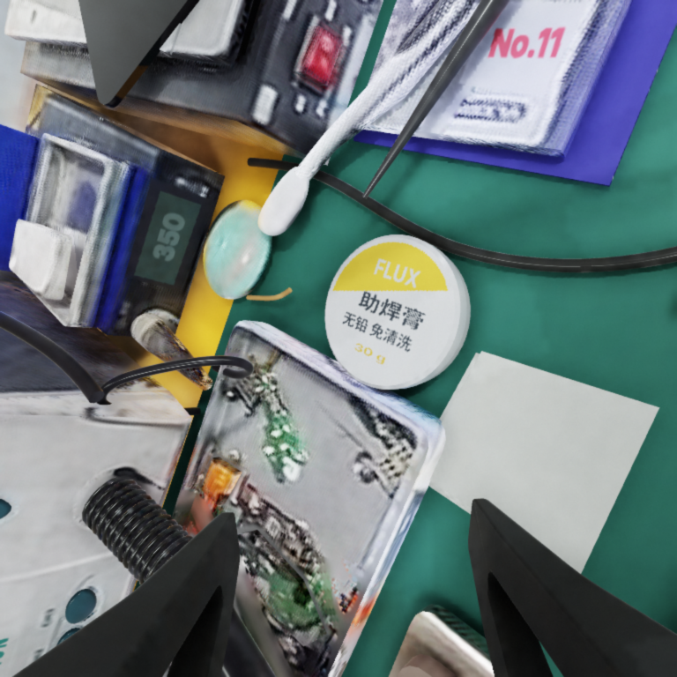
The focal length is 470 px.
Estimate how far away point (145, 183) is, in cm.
19.4
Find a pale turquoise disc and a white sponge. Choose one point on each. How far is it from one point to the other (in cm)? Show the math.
Pale turquoise disc: at (250, 253), depth: about 19.1 cm
White sponge: at (42, 271), depth: about 18.9 cm
Difference in the image plane: about 8.3 cm
Depth difference = 19.1 - 18.9 = 0.2 cm
Total distance = sqrt(difference in the image plane^2 + depth difference^2) = sqrt(8.3^2 + 0.2^2) = 8.3 cm
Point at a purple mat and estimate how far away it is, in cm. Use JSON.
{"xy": [621, 89], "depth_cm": 12.3}
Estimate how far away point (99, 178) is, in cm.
19.7
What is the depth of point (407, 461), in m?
0.153
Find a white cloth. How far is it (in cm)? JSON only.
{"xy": [507, 456], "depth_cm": 13.4}
